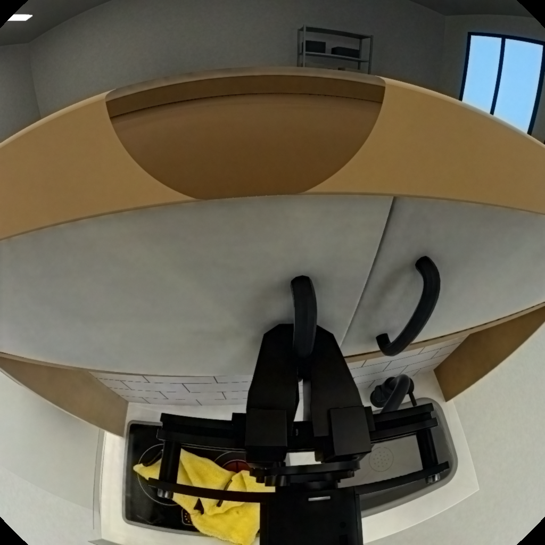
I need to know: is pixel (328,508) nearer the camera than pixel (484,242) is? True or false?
true
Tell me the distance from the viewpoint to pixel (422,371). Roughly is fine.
0.40m
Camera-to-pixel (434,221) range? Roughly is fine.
0.08m
